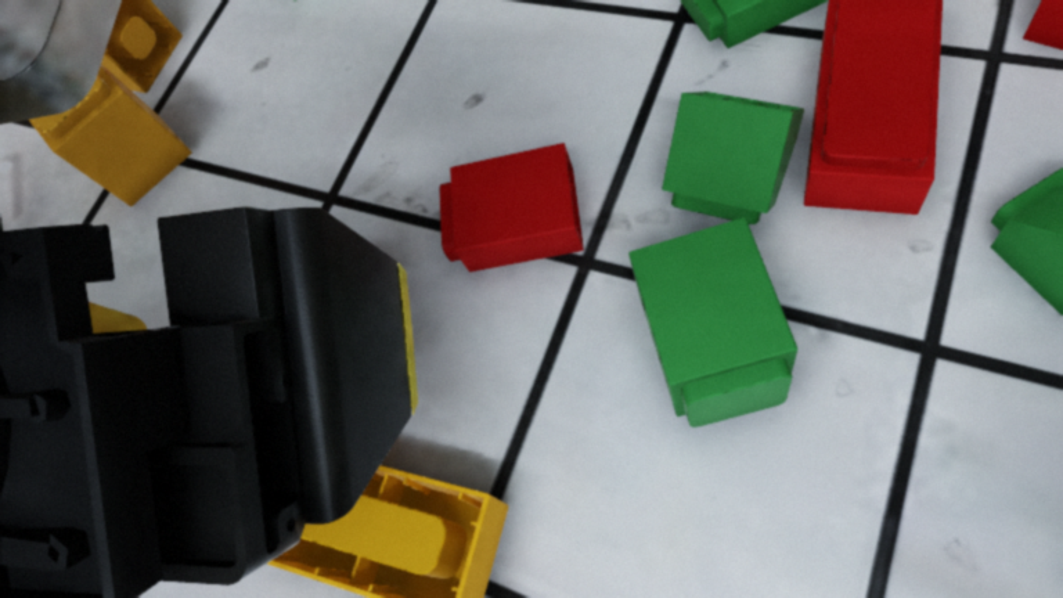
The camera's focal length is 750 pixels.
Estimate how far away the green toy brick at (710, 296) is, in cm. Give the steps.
Real span ≈ 5.0 cm
Edges: (690, 232), (746, 413)
Span in pixels = √((746 - 690)² + (413 - 232)²) = 189 px
Distance from the camera = focal length · real span / span in pixels = 750 · 5.0 / 189 = 19.8 cm
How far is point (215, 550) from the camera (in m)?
0.128
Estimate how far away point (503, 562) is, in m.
0.206
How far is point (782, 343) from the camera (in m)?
0.179
